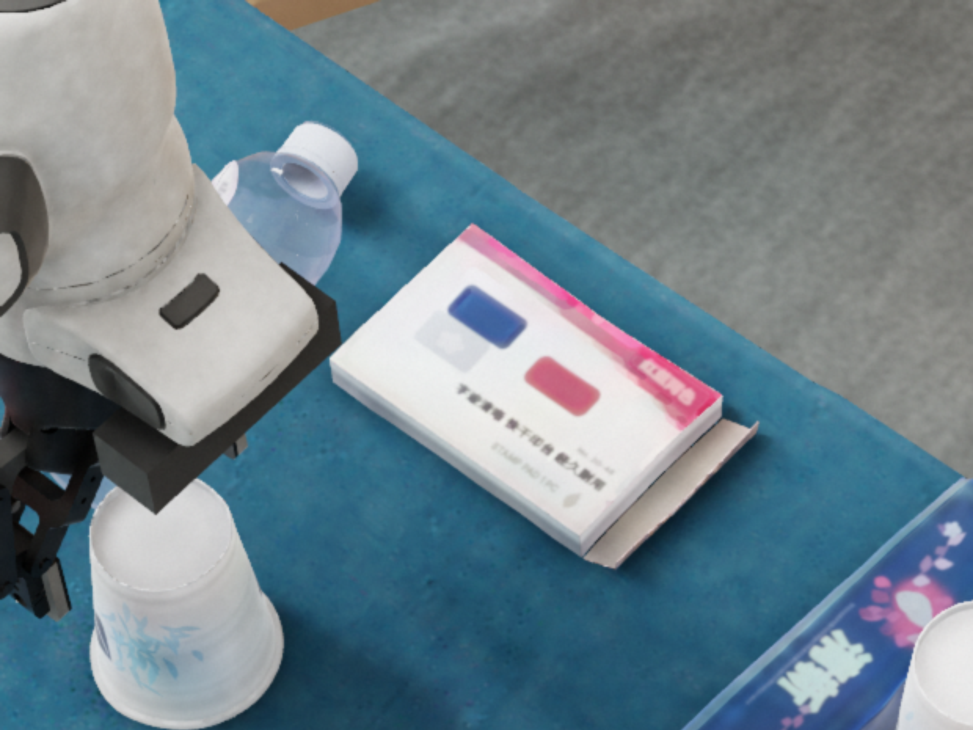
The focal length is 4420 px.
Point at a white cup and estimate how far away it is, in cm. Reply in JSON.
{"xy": [154, 624], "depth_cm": 163.3}
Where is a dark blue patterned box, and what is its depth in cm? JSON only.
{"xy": [774, 724], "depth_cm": 163.0}
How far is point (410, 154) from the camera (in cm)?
182.2
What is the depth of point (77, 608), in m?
1.715
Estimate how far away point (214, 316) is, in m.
1.438
